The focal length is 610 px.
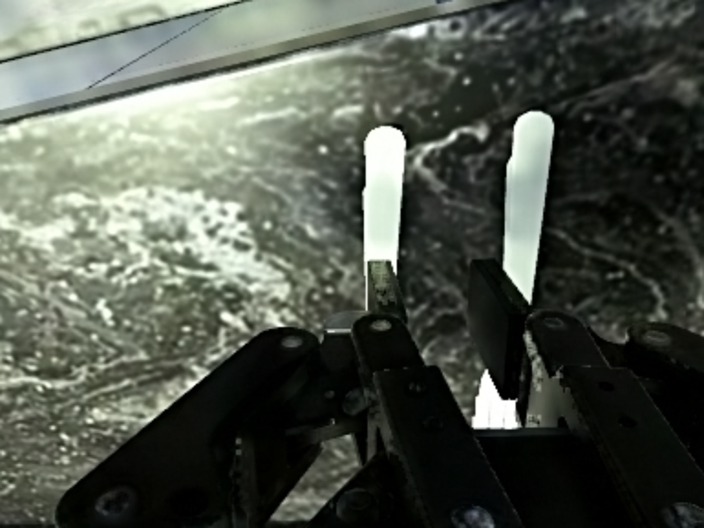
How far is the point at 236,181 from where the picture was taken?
0.207 metres

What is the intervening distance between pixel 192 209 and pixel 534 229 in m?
0.118

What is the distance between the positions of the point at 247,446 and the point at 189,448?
11 millimetres

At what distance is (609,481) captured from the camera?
0.084m

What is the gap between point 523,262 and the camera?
0.703 ft

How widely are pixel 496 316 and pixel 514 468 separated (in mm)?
58

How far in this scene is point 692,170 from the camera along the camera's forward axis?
0.212 metres

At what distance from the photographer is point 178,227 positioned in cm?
21.4

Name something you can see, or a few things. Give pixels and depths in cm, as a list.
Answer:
- disposable fork (522, 196): 20.5 cm
- counter door (384, 174): 20.2 cm

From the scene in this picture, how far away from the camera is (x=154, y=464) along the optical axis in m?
0.089

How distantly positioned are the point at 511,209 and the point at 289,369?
0.121 meters

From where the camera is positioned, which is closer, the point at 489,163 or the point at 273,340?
the point at 273,340

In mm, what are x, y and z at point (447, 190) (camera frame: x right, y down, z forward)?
(32, -25, 212)

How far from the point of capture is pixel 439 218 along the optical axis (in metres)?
0.217

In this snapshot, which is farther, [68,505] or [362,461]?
[362,461]

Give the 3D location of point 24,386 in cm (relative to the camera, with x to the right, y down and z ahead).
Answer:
(-13.4, 5.0, 24.3)

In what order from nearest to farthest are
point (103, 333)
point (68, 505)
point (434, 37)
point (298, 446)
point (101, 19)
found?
point (68, 505)
point (298, 446)
point (434, 37)
point (103, 333)
point (101, 19)

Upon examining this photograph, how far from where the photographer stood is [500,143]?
0.673 ft
